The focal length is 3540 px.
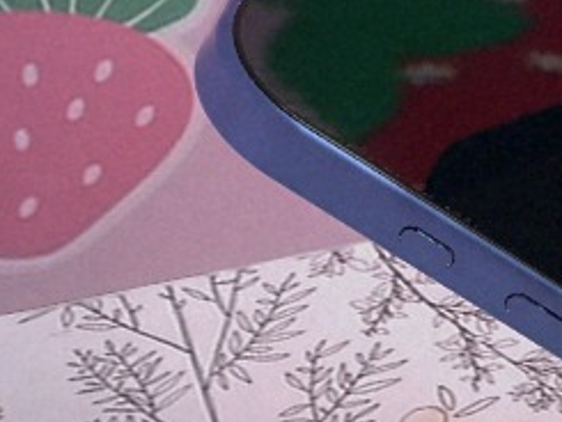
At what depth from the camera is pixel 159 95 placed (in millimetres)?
805

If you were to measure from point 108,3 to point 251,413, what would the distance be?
12.7 centimetres

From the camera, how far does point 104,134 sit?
80.9 centimetres

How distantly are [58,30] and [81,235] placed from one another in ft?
0.178

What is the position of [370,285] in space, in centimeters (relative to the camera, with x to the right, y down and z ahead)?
(1.9, 1.6, 73.7)

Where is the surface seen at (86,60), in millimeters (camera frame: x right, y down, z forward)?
(-44, -34, 798)

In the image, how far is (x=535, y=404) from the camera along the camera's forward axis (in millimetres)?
691

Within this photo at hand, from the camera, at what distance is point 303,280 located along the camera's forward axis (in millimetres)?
743

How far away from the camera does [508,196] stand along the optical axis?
14.50 inches

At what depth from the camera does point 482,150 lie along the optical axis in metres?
0.372

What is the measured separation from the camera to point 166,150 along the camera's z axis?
2.666 feet

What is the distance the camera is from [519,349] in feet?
2.323

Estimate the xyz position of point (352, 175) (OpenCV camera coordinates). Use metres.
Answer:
(0.007, -0.004, 0.360)

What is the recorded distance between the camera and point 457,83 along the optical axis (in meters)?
0.378
